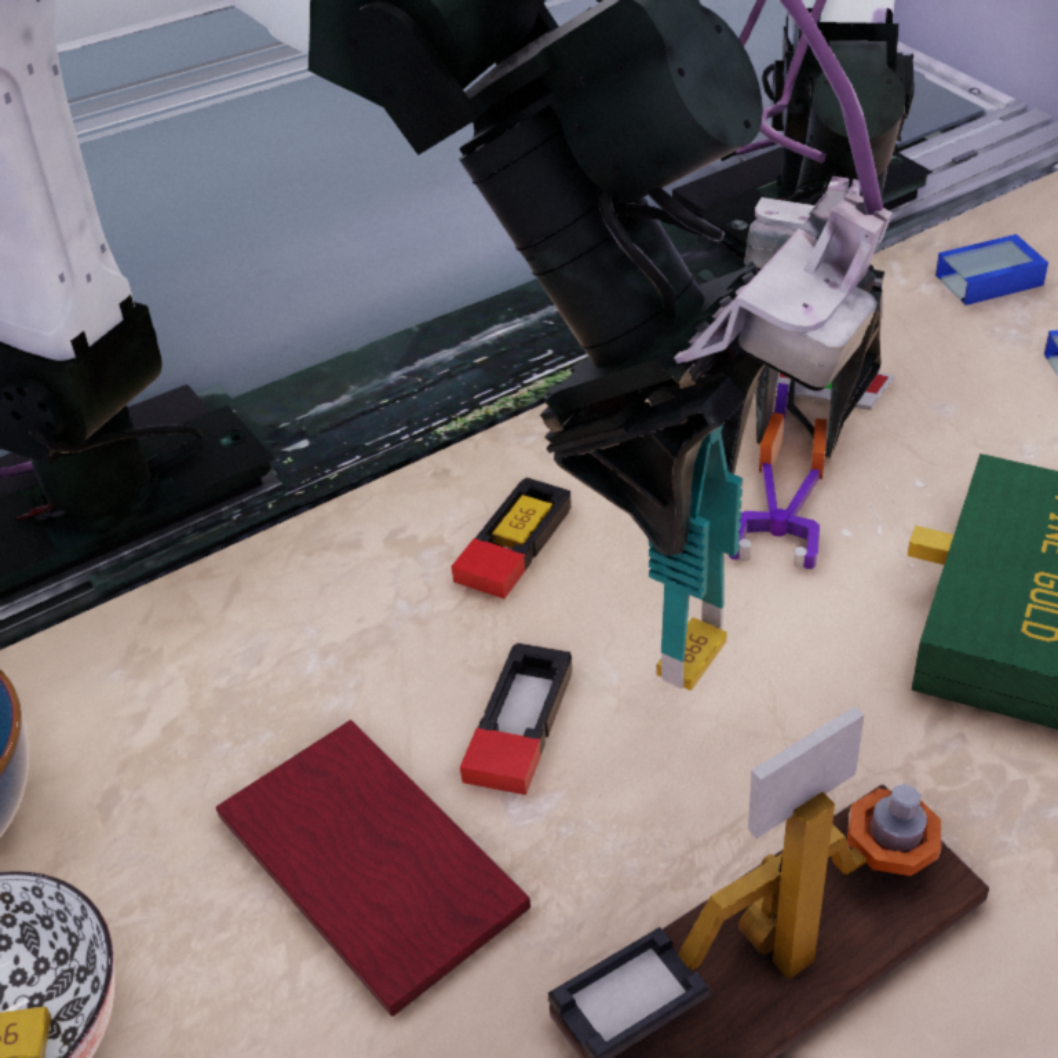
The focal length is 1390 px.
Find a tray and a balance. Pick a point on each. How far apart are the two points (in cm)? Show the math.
Tray: pixel (529, 711), depth ≈ 77.7 cm
Balance: pixel (852, 887), depth ≈ 68.7 cm
Difference in the image plane ≈ 18.7 cm
Depth difference = 77.7 - 68.7 = 9.0 cm
Distance = √(difference in the image plane² + depth difference²) = √(18.7² + 9.0²) = 20.8 cm
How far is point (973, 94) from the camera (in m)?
1.353
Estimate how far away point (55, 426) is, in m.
0.771
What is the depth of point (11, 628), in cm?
82.2
